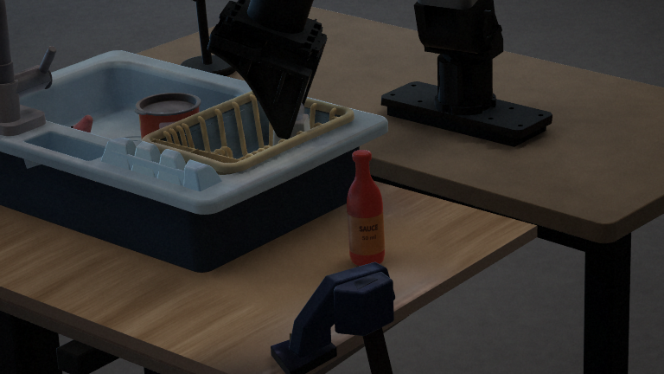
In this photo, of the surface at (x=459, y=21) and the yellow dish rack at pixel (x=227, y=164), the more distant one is the surface at (x=459, y=21).
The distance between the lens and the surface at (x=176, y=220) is 5.7 feet.
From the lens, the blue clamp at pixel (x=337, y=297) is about 5.1 feet away.
